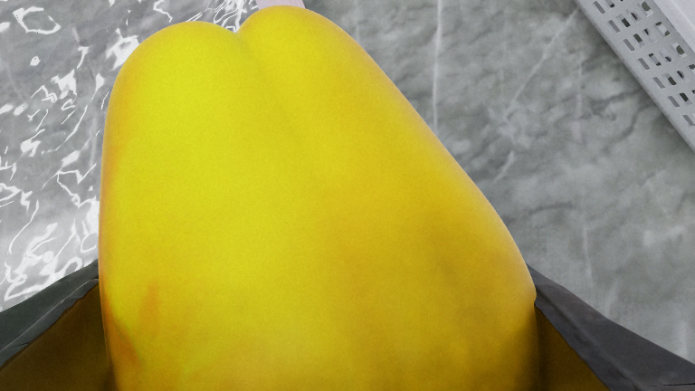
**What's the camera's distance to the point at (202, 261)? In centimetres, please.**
It's 10.5 centimetres away.

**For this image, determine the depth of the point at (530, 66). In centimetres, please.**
Depth: 39.8 centimetres.

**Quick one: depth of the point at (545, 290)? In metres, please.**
Its depth is about 0.124 metres.

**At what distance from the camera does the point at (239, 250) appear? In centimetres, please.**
The point at (239, 250) sits about 10.4 centimetres away.

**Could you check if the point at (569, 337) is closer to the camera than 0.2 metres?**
Yep.

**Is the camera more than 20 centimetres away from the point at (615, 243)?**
Yep.

